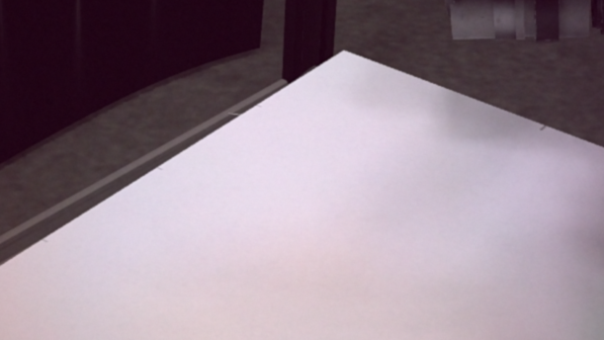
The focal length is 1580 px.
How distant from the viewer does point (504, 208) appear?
1199mm

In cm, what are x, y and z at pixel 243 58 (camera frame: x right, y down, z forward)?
(-10.1, -19.2, 273.2)

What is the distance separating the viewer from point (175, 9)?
2571mm

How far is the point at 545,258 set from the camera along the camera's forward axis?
3.759ft

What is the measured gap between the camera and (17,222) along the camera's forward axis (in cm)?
228.4

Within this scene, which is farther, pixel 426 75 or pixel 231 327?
pixel 426 75

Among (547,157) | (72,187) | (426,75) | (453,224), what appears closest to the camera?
(453,224)

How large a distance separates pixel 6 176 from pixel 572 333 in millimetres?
1460

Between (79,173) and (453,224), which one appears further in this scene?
(79,173)

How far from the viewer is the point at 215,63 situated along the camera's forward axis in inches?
106.79

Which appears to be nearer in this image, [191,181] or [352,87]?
[191,181]

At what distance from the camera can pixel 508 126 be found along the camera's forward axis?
1298mm

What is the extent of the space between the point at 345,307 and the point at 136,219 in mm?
178

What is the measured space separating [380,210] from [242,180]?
0.358 ft

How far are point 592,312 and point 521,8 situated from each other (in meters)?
0.295

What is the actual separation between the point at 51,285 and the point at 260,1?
1641mm

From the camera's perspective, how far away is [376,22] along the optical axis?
113.03 inches

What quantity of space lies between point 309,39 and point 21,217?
1.744ft

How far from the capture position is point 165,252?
112.6 centimetres

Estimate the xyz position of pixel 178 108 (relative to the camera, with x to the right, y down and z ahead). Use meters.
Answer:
(-0.202, -0.101, 2.580)

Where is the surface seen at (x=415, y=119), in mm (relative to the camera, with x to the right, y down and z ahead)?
(94, -42, 1302)

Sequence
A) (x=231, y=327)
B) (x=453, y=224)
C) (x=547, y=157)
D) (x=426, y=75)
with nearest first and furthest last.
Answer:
1. (x=231, y=327)
2. (x=453, y=224)
3. (x=547, y=157)
4. (x=426, y=75)

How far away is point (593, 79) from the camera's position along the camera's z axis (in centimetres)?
272.4
